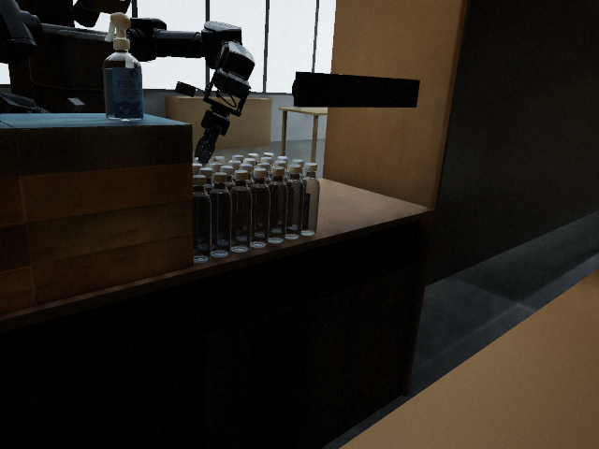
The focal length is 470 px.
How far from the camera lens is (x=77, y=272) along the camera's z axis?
0.90 meters

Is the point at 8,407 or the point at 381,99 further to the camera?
the point at 381,99

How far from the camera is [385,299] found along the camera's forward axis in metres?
1.68

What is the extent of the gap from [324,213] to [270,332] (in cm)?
45.1

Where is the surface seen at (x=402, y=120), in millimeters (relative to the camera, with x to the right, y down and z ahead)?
(387, -390, 1743)

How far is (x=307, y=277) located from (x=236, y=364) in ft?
1.07

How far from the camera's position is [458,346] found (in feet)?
7.74

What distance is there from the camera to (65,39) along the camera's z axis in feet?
4.38

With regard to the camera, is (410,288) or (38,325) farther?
(410,288)

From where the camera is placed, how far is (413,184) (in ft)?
5.76

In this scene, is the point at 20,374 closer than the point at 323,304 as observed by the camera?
Yes

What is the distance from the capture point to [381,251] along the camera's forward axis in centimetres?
163.8

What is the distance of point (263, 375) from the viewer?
134.2cm

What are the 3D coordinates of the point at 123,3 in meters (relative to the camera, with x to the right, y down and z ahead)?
(-0.516, -0.648, 1.364)

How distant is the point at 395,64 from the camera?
172.7cm

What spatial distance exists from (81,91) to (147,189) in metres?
0.68

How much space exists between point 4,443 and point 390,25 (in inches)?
66.06
